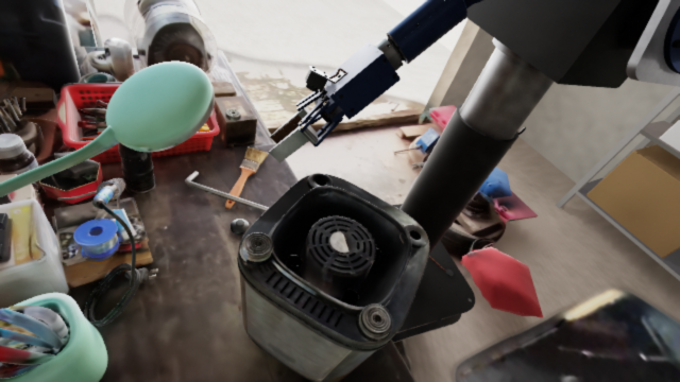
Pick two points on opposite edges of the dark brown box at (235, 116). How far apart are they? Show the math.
Physical size ≈ 12.6 cm
Endpoints: (232, 96), (240, 146)
Size in the image = √((240 - 232)² + (146 - 96)²) = 51 px
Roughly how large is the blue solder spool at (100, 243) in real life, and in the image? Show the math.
Physical size ≈ 6.9 cm
Endpoints: (90, 220), (108, 259)
Size in the image = √((108 - 90)² + (259 - 220)²) = 43 px
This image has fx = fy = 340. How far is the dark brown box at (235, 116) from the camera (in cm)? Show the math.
Distance = focal length × physical size / size in the image = 340 × 12.6 / 51 = 84.0 cm
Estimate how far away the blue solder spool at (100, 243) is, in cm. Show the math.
Distance = focal length × physical size / size in the image = 340 × 6.9 / 43 = 54.6 cm
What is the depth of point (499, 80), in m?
0.71
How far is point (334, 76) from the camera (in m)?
0.44
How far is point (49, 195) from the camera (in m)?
0.62
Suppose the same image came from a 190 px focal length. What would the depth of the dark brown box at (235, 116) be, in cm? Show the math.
Distance = focal length × physical size / size in the image = 190 × 12.6 / 51 = 46.9 cm
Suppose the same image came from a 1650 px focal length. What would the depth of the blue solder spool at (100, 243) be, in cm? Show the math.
Distance = focal length × physical size / size in the image = 1650 × 6.9 / 43 = 264.8 cm
